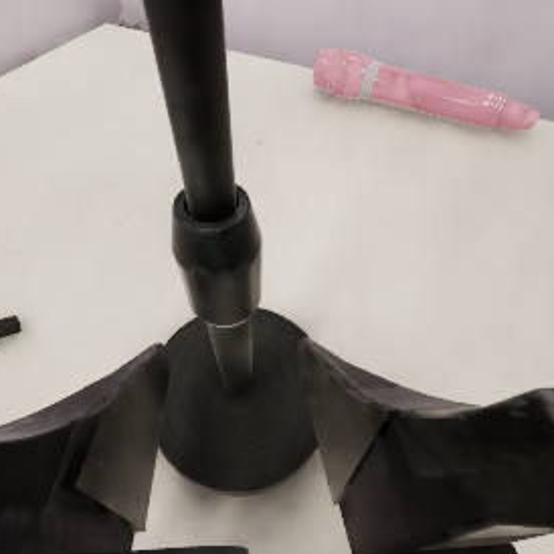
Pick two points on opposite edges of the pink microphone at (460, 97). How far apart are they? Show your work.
Physical size ≈ 23.3 cm
Opposite edges: (315, 66), (539, 115)
Size in pixels = √((539 - 315)² + (115 - 66)²) = 229 px
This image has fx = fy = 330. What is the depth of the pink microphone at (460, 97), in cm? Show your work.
Distance from the camera = focal length · physical size / size in pixels = 330 · 23.3 / 229 = 33.6 cm
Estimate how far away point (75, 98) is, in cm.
40.8
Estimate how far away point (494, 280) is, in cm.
24.7
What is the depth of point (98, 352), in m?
0.221
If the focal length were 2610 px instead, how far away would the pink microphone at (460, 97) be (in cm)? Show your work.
Distance from the camera = focal length · physical size / size in pixels = 2610 · 23.3 / 229 = 265.6 cm
